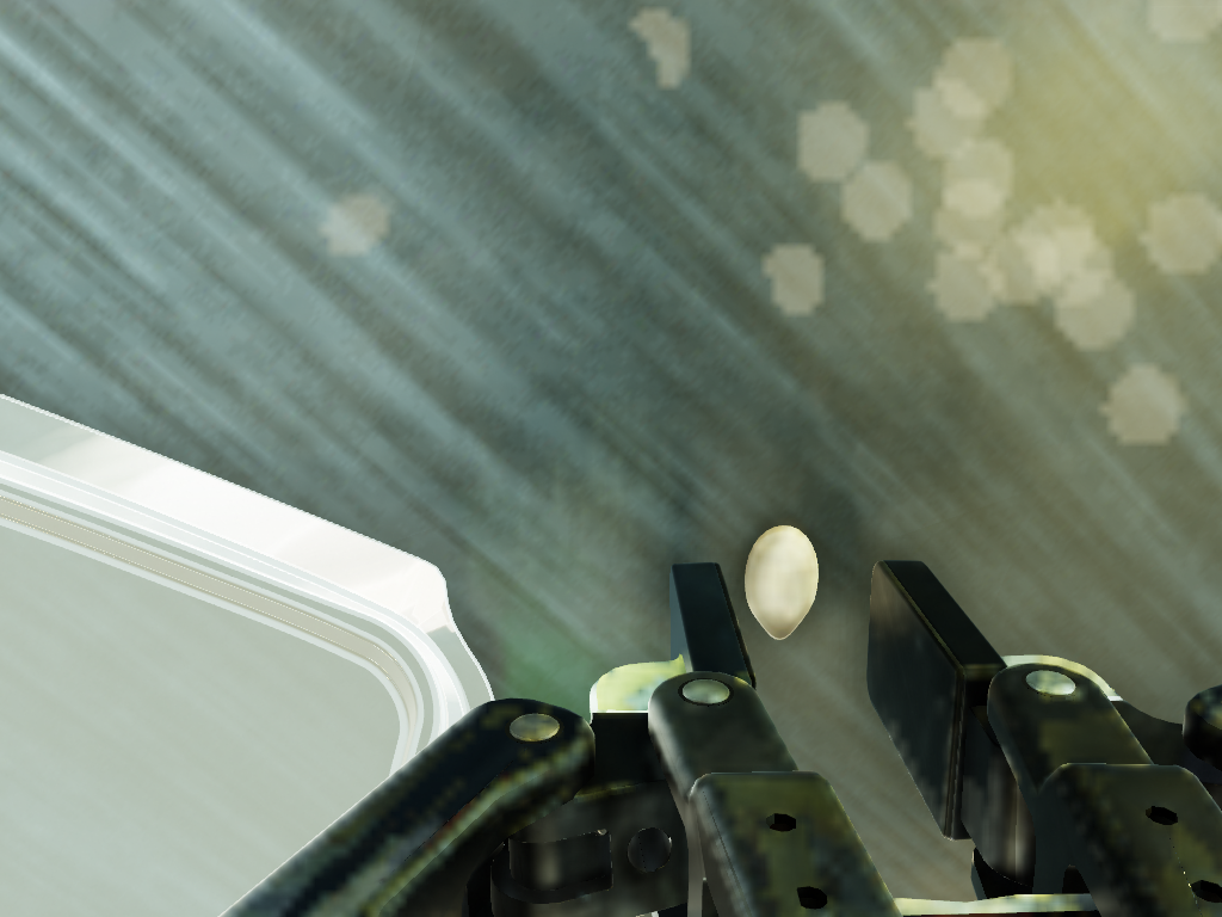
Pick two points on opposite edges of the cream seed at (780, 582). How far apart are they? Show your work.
Real size ≈ 1.1 cm
Edge pixels: (744, 582), (817, 582)
Size in pixels = 817 - 744 = 73 px
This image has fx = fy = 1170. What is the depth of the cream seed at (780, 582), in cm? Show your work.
Distance from the camera = focal length * real size / size in pixels = 1170 * 1.1 / 73 = 17.6 cm
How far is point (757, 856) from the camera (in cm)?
8.8
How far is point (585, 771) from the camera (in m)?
0.12
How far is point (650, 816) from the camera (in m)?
0.12
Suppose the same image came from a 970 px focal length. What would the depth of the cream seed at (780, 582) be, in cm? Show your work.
Distance from the camera = focal length * real size / size in pixels = 970 * 1.1 / 73 = 14.6 cm
